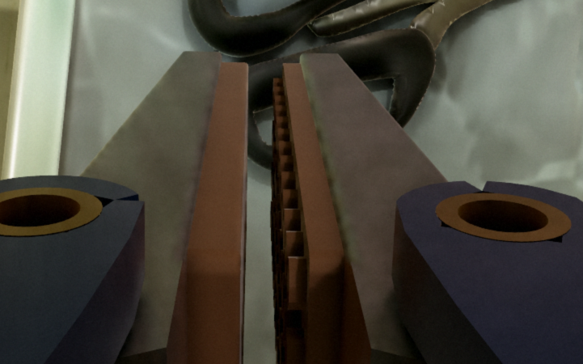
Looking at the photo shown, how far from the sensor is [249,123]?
0.27 m

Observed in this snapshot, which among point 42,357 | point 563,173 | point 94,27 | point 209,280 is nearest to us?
point 42,357

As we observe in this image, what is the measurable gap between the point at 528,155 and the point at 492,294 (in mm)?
287

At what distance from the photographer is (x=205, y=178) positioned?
6.1 cm

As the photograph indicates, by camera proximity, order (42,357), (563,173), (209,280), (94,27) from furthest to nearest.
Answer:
(563,173)
(94,27)
(209,280)
(42,357)

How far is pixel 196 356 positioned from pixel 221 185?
1.3 centimetres

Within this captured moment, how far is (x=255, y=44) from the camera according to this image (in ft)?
0.88

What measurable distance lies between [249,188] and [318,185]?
8.45 inches

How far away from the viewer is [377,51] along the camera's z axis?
0.920ft

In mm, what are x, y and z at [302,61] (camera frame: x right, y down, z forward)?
(1, -13, 96)

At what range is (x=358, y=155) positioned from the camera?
0.209 feet

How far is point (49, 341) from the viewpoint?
29mm

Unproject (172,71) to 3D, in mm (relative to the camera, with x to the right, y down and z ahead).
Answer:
(-12, -11, 88)

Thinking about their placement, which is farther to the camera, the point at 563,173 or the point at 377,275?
the point at 563,173

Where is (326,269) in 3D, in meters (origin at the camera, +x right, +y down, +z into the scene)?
(0.002, 0.005, 0.049)

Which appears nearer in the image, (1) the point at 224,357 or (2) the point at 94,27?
(1) the point at 224,357

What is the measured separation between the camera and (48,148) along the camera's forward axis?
253 millimetres

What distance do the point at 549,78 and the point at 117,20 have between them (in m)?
0.15

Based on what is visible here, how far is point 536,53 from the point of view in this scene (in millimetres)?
313

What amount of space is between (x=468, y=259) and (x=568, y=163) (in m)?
0.29

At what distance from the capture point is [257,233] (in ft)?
0.90

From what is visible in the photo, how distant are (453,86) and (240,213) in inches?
10.03

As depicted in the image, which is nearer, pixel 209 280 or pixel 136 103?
pixel 209 280
